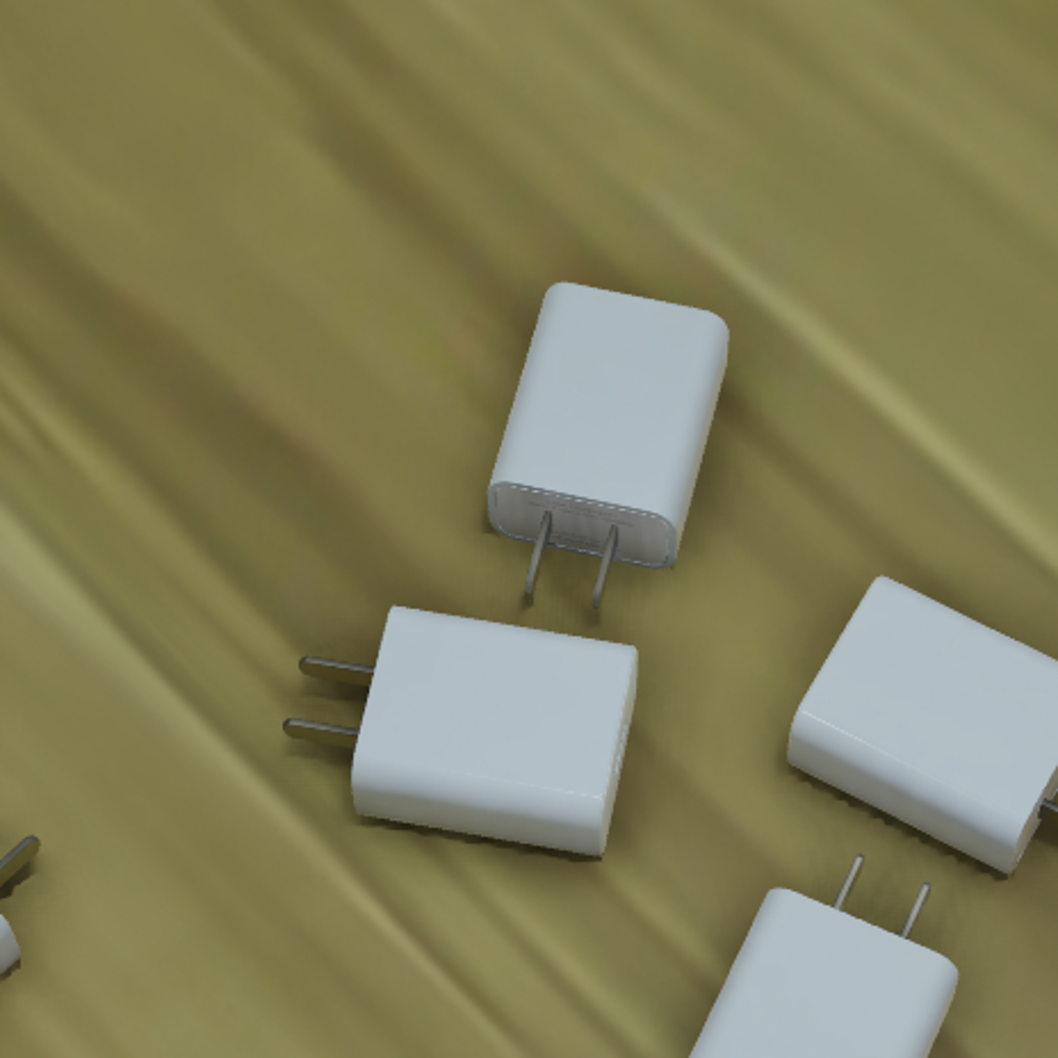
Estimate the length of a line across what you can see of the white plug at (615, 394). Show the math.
Actual size ≈ 5.0 cm
Endpoints: (574, 551), (641, 296)
Apparent size = √((641 − 574)² + (551 − 296)²) = 264 px
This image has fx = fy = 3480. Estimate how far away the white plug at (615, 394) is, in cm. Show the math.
Distance from the camera = focal length × actual size / apparent size = 3480 × 5.0 / 264 = 65.9 cm
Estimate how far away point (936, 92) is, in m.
0.715
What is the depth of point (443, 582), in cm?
66.2
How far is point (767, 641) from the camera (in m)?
0.655
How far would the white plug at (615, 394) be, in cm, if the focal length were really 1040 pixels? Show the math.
Distance from the camera = focal length × actual size / apparent size = 1040 × 5.0 / 264 = 19.7 cm
